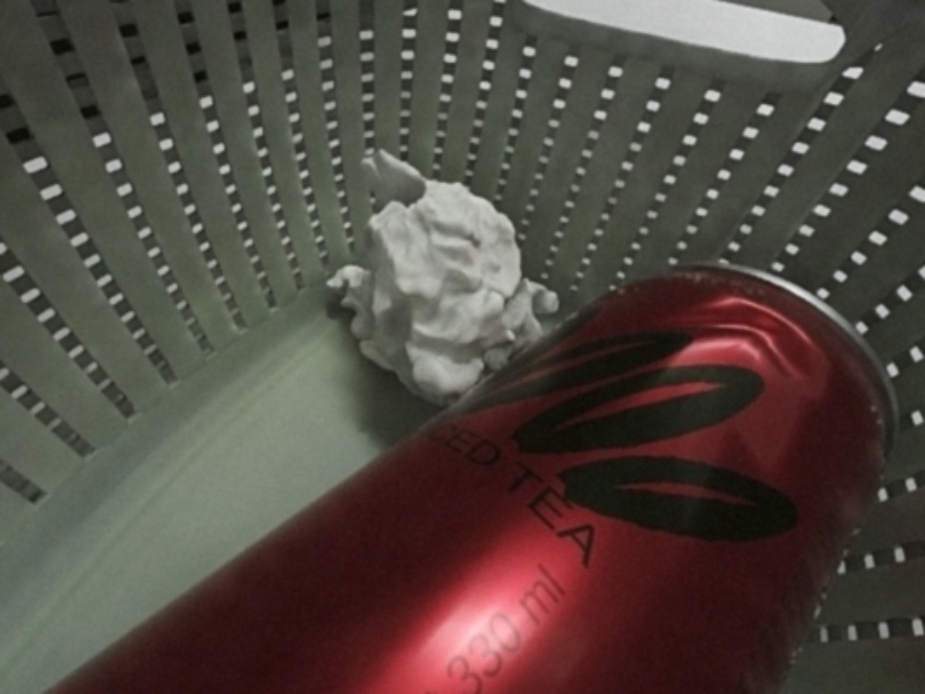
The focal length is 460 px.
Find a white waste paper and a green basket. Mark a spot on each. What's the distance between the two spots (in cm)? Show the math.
White waste paper: at (432, 256), depth ≈ 8.6 cm
Green basket: at (292, 433), depth ≈ 11.4 cm
Offset across the image ≈ 5.3 cm
Depth offset = 11.4 - 8.6 = 2.8 cm
Straight-line distance = sqrt(offset across the image^2 + depth offset^2) = sqrt(5.3^2 + 2.8^2) = 6.0 cm
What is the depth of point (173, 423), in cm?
11.4
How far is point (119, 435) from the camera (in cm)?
10.4
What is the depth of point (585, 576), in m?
0.045
